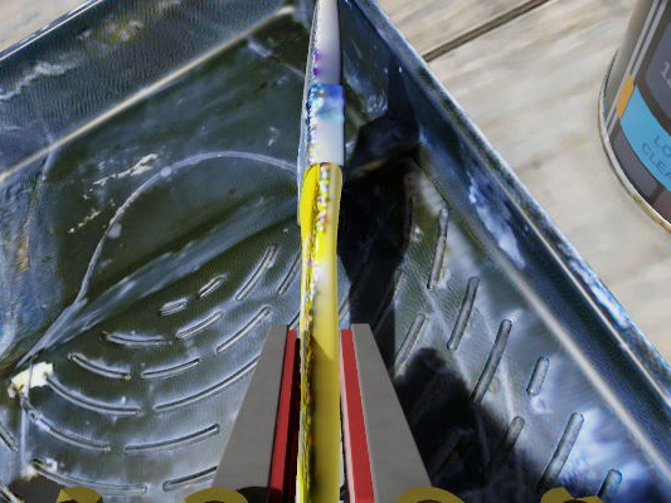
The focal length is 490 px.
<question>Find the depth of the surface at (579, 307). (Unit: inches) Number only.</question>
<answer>5.8</answer>
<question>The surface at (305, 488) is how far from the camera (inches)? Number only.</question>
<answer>4.6</answer>
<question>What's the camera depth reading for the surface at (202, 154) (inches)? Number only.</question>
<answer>10.2</answer>
